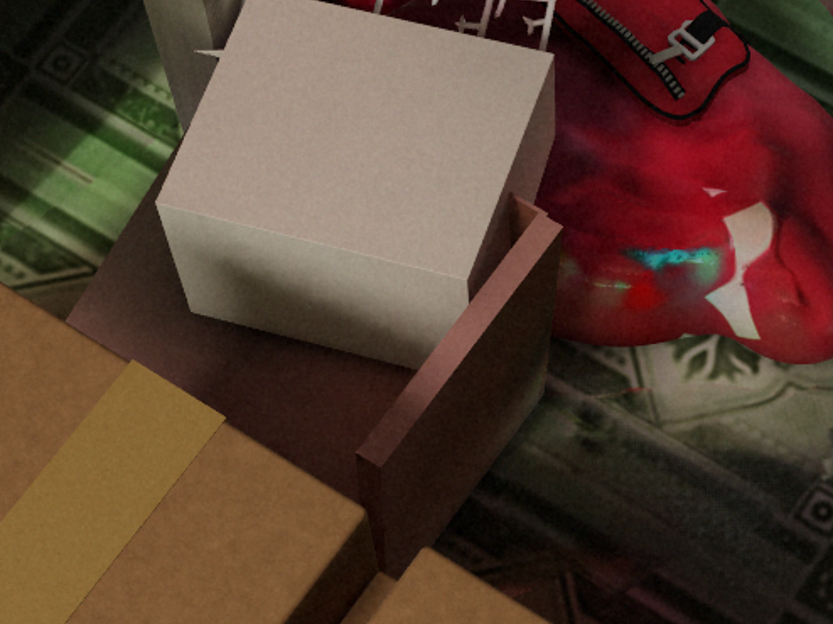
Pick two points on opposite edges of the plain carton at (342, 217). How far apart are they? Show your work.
Physical span ≈ 16.8 cm
Edge pixels: (311, 342), (393, 18)
Span in the image = √((393 - 311)² + (342 - 18)²) = 334 px
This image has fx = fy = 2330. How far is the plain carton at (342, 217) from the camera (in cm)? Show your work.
Distance from the camera = focal length × physical span / span in the image = 2330 × 16.8 / 334 = 117.2 cm
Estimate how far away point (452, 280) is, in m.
1.08
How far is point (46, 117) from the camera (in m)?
1.38
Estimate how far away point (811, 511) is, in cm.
126.0
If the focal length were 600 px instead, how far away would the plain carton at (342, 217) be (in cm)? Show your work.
Distance from the camera = focal length × physical span / span in the image = 600 × 16.8 / 334 = 30.2 cm
